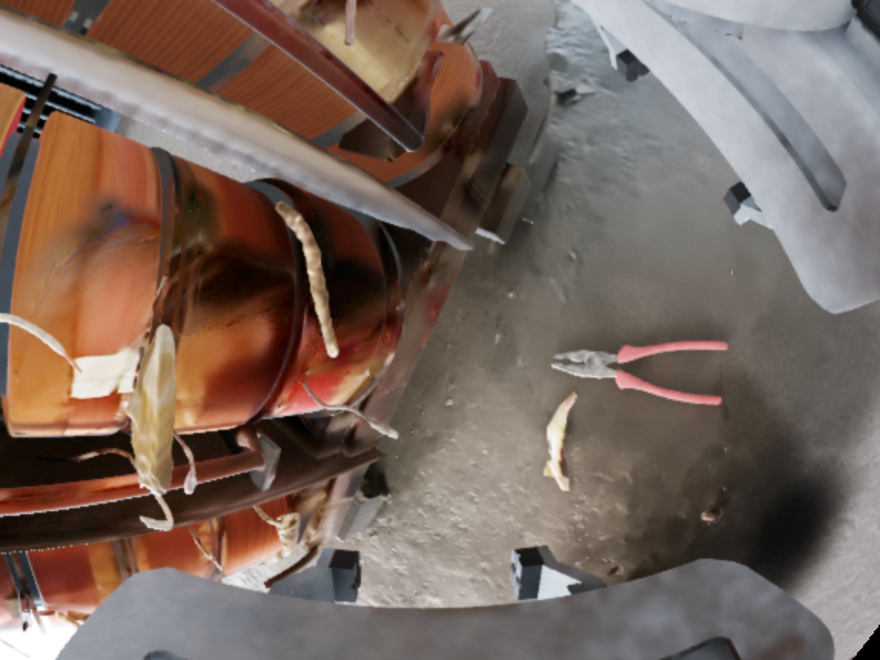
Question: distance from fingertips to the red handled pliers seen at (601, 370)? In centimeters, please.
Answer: 33.9

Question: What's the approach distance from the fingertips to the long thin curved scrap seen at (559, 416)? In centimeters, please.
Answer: 29.4

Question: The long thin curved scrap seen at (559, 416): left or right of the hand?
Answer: right

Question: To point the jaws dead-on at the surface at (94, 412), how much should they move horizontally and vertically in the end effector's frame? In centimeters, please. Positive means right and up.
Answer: [-19.5, 4.6]

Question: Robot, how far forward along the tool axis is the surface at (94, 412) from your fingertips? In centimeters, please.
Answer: 2.1

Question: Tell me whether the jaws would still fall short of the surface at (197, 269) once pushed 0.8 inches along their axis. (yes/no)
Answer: yes

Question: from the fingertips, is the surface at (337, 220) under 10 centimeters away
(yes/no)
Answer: no

